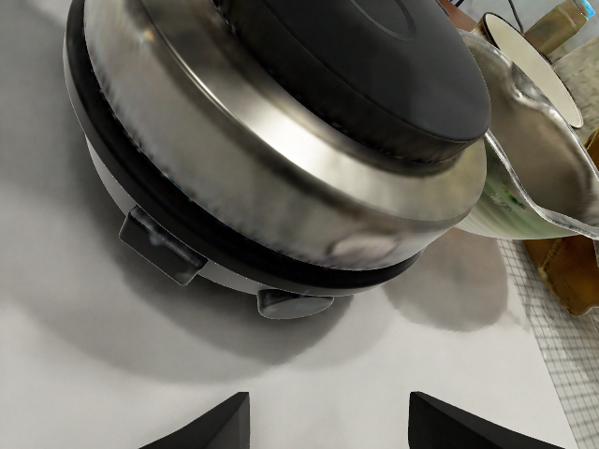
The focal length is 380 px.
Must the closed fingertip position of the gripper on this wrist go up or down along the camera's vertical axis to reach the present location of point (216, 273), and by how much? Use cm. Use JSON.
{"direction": "up", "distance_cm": 3.5}

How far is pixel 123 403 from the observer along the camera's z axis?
0.10 meters

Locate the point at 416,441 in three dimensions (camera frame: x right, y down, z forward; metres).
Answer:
(0.028, 0.052, 0.090)

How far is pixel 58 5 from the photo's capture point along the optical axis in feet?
0.47

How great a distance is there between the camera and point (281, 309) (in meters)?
0.11

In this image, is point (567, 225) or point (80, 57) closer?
point (80, 57)

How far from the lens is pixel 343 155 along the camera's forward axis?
0.262 ft

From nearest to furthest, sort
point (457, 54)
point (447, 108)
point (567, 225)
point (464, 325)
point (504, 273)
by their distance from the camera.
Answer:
1. point (447, 108)
2. point (457, 54)
3. point (567, 225)
4. point (464, 325)
5. point (504, 273)

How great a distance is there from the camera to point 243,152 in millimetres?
72

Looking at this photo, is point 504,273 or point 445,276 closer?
point 445,276

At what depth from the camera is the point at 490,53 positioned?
0.22 meters

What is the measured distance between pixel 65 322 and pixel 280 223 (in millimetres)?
63

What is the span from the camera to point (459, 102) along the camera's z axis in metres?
0.10

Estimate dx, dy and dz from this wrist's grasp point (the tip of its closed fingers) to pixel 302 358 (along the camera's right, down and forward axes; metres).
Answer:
(-0.006, -0.003, 0.032)

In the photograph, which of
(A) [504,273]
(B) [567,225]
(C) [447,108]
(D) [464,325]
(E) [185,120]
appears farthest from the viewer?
(A) [504,273]

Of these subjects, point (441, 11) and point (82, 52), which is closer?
point (82, 52)

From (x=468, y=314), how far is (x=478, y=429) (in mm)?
141

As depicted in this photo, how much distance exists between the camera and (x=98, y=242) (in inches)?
4.37

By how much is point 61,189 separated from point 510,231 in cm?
18.2

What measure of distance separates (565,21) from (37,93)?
539mm

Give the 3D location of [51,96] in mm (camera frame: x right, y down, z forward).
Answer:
(-81, -42, 124)

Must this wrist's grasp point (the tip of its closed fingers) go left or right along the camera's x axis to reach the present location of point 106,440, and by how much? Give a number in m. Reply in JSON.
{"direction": "left", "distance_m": 0.054}

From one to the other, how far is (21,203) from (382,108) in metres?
0.10

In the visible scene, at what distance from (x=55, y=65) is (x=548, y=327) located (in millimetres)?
283

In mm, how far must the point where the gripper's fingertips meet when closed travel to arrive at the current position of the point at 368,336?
57

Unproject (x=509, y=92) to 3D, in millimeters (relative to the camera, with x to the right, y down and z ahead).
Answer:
(129, -81, 234)

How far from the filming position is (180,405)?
103mm
